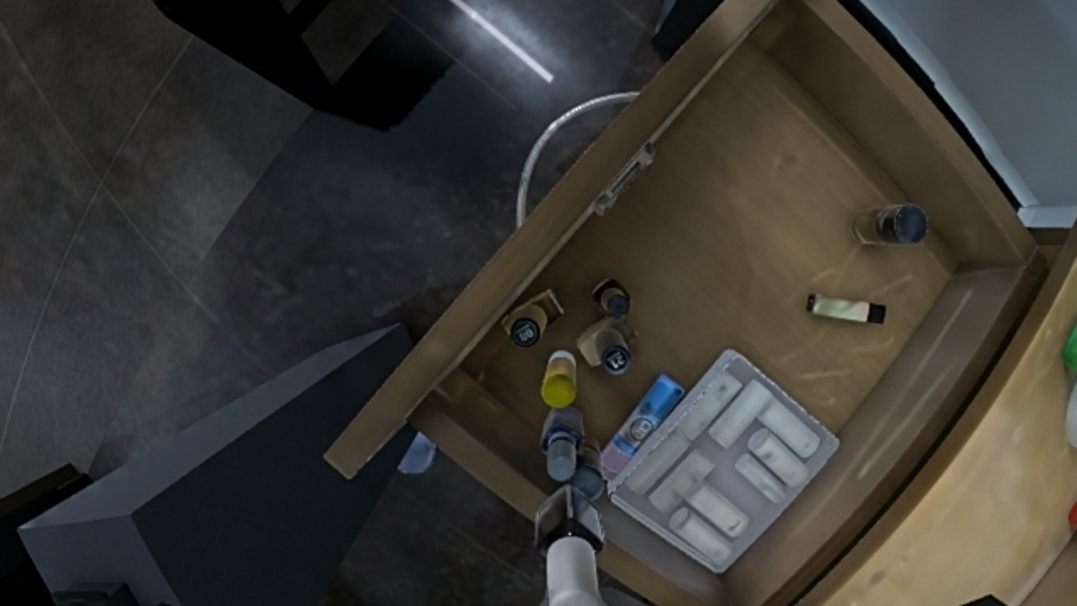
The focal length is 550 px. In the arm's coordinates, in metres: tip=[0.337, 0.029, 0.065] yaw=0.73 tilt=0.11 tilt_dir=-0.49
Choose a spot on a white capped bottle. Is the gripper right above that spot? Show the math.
White capped bottle: at (585, 522)
Spot straight below the gripper: (571, 552)
Offset right in the picture ≈ 0.005 m
Offset up in the picture ≈ 0.007 m
Picture right, in the arm's axes = (cos(yaw), sin(yaw)) = (cos(0.73), sin(0.73)) = (0.745, 0.667)
Picture up, in the arm's axes = (-sin(yaw), cos(yaw)) = (-0.667, 0.745)
Move = offset right · picture right + offset up · picture up = 0.005 · (0.745, 0.667) + 0.007 · (-0.667, 0.745) = (-0.001, 0.009) m
Goal = tip + move = (0.337, 0.029) + (-0.001, 0.009) = (0.336, 0.038) m
Distance to move = √((-0.001)² + 0.009²) = 0.009 m
Lined up (within 0.02 m)? 0.009 < 0.02, so yes
